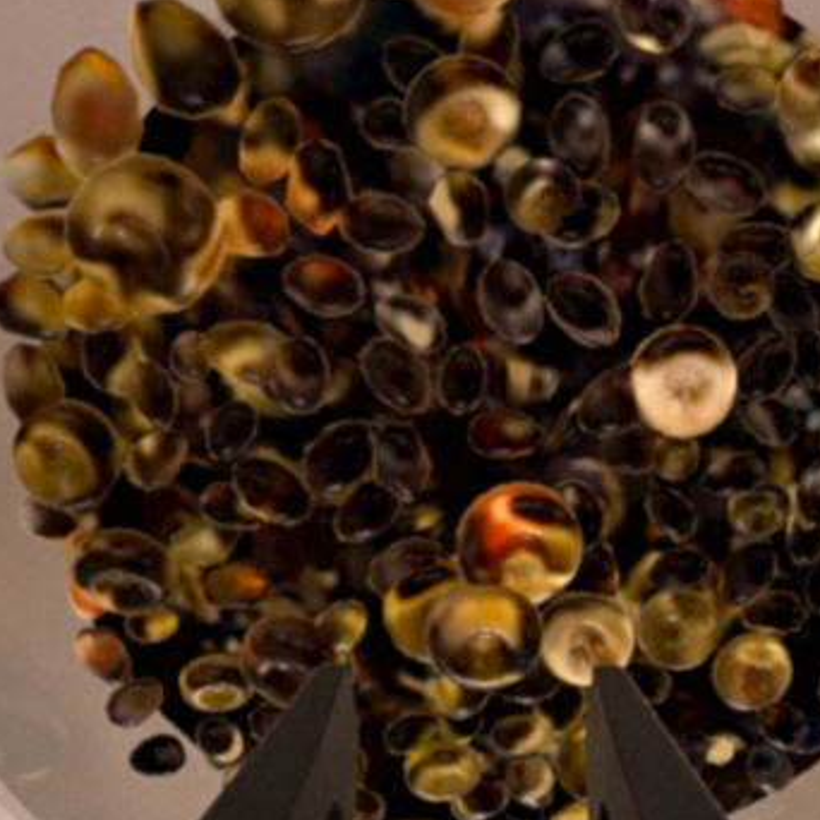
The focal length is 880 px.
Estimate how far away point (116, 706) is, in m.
0.127
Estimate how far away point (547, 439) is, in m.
0.139
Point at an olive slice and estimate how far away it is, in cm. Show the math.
Pixel: (519, 557)
Edge pixels: (460, 520), (580, 557)
Apparent size = sqrt((580 - 460)^2 + (557 - 520)^2) = 126 px
Actual size ≈ 1.7 cm
Depth = focal length * actual size / apparent size = 880 * 1.7 / 126 = 11.9 cm
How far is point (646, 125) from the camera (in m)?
0.118
